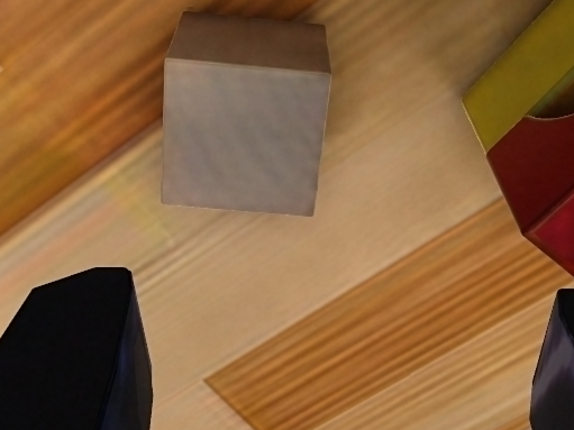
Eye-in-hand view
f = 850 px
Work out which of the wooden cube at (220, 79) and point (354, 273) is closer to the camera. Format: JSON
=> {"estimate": "wooden cube at (220, 79)"}
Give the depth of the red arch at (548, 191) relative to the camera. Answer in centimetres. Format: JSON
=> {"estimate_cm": 13.2}
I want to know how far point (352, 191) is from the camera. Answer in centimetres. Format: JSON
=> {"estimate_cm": 19.5}
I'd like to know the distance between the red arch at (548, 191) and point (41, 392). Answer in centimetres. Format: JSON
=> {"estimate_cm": 8.3}
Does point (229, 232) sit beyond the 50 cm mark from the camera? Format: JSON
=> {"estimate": false}
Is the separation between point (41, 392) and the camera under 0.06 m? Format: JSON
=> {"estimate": false}
